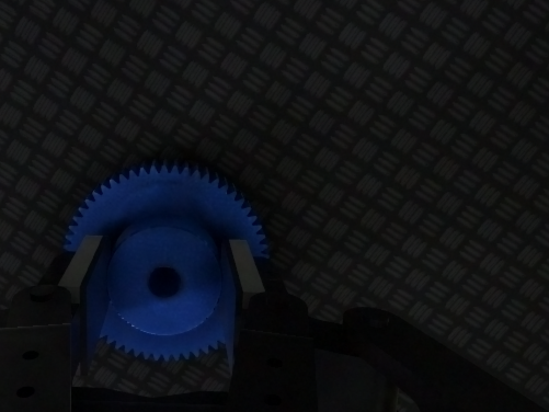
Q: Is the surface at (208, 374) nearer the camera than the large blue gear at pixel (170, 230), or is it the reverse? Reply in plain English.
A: Of the surface at (208, 374) and the large blue gear at pixel (170, 230), nearest the camera position is the large blue gear at pixel (170, 230).
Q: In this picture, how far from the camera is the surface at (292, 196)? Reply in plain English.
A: The camera sees the surface at (292, 196) at a depth of 17.4 cm.
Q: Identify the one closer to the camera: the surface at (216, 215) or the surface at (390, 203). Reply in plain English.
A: The surface at (216, 215) and the surface at (390, 203) differ in depth, and the closer of them is the surface at (216, 215).
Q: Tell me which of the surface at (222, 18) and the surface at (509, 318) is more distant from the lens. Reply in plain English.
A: Of the surface at (222, 18) and the surface at (509, 318), the one farther from the camera is the surface at (509, 318).
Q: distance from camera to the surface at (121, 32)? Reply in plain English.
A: From where the picture was taken, the surface at (121, 32) is about 15.0 cm away.
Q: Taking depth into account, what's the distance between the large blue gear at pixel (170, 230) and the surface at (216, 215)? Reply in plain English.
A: A string stretched from the large blue gear at pixel (170, 230) to the surface at (216, 215) would measure 1.7 cm.
